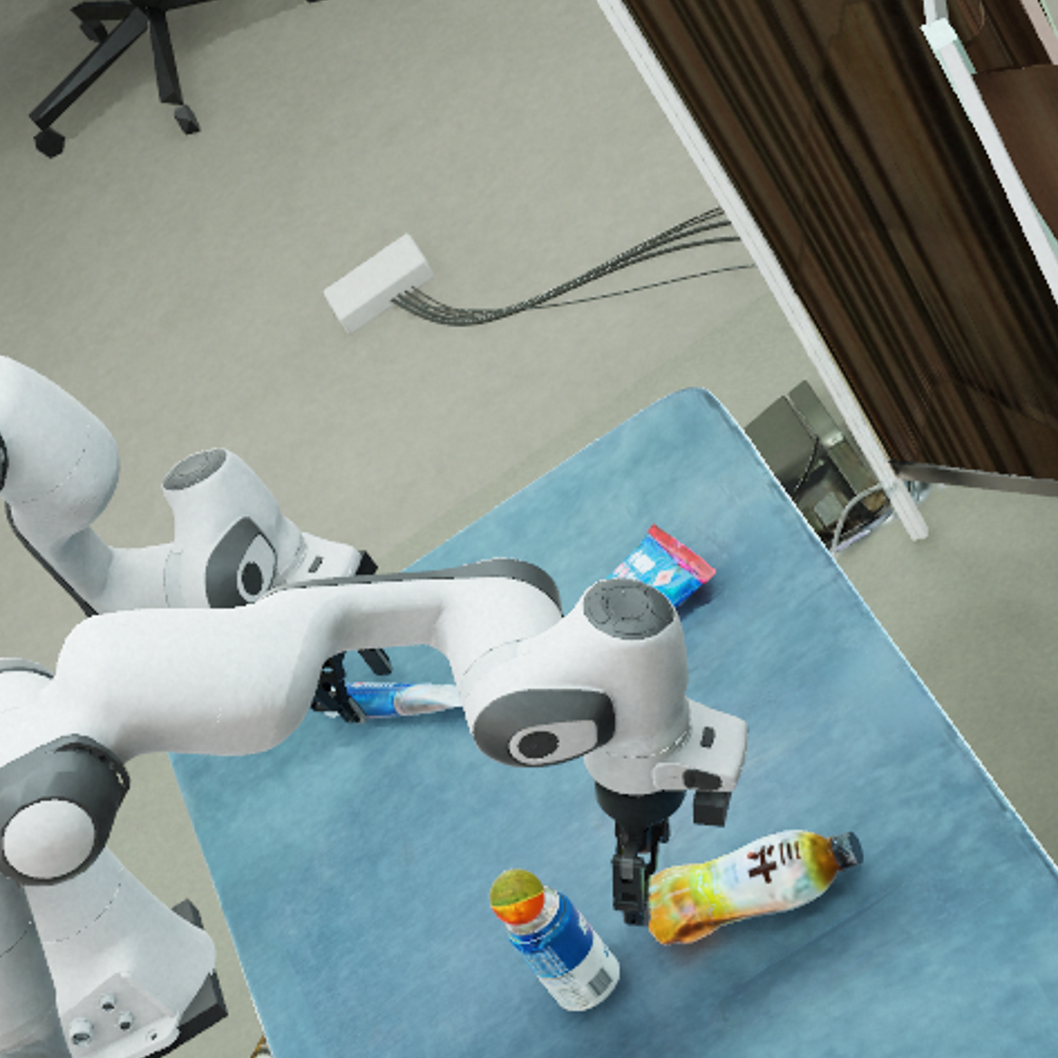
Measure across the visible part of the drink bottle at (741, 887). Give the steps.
True span ≈ 5.9 cm
Opposite edges: (730, 852), (751, 916)
Apparent span = √((751 - 730)² + (916 - 852)²) = 67 px
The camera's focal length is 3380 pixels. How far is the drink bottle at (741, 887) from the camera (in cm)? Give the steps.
Distance from the camera = focal length · true span / apparent span = 3380 · 5.9 / 67 = 297.6 cm
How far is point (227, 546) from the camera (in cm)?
319.4
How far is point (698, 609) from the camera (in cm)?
330.5
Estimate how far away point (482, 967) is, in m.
3.111
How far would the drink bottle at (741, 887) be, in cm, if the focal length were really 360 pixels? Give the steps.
Distance from the camera = focal length · true span / apparent span = 360 · 5.9 / 67 = 31.7 cm
